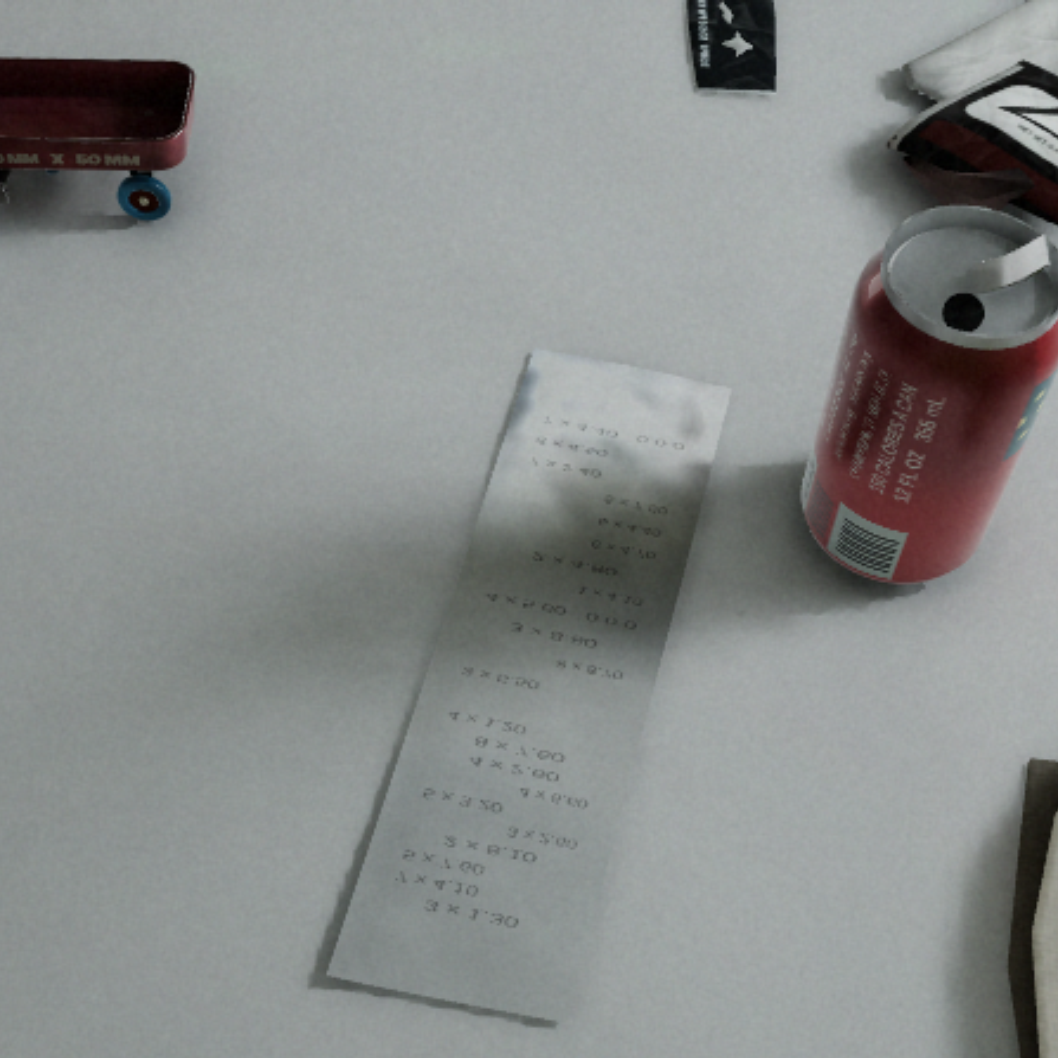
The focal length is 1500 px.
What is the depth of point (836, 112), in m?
0.666
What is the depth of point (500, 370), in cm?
57.1
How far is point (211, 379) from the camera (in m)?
0.563
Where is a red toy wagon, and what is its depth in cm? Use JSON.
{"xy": [1, 110], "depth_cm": 60.7}
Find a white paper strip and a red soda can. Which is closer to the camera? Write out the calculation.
White paper strip: at (562, 730), depth ~ 48.2 cm
Red soda can: at (957, 394), depth ~ 43.3 cm
Depths: 43.3 < 48.2
Closer: red soda can
